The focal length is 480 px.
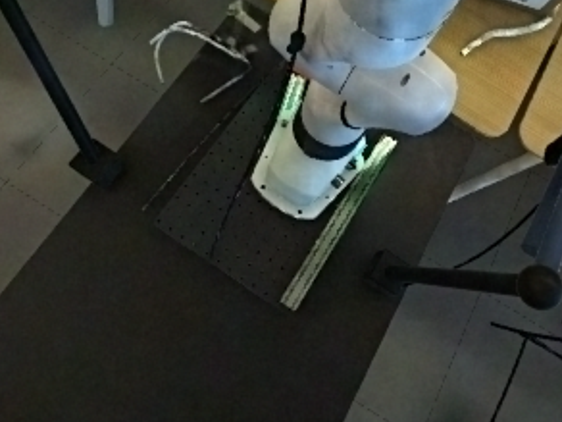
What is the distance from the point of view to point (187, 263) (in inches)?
35.52

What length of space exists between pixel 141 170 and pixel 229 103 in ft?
0.69

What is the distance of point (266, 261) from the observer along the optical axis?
89.9cm

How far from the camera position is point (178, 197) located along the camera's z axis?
3.016 feet

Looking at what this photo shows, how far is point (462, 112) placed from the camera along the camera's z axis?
1.02 metres

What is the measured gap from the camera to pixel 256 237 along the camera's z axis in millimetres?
905

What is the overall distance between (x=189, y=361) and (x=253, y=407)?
130 mm

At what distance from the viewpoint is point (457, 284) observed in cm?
64.0

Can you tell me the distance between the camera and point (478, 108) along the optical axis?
1.02m

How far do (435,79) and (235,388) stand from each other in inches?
24.03

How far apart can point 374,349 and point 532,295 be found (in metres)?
0.45

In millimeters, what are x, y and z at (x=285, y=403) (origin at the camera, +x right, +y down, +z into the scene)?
(15, 313, 875)

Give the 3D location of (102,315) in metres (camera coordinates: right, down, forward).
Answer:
(-0.289, 0.164, 0.880)

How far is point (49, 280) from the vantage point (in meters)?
0.88

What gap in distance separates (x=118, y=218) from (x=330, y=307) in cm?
41.0

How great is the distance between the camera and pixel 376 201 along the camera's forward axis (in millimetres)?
945

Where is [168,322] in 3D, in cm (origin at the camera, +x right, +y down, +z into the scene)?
(-18.3, 18.0, 88.4)

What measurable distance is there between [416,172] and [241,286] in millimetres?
405
